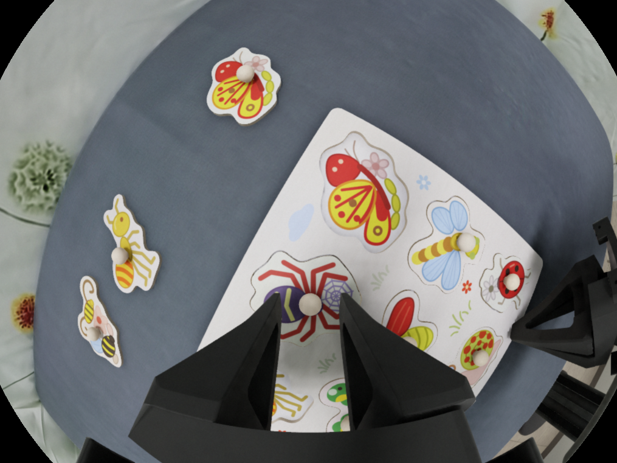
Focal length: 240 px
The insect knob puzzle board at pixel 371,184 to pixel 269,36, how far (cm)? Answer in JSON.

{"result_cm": 15}

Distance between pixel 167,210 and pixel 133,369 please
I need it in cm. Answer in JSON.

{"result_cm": 14}

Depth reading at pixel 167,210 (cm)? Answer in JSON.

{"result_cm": 14}

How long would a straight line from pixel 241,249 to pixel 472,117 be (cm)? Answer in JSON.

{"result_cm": 20}

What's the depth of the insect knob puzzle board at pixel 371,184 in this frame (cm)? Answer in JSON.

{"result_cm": 14}

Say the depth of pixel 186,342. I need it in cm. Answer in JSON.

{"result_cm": 14}

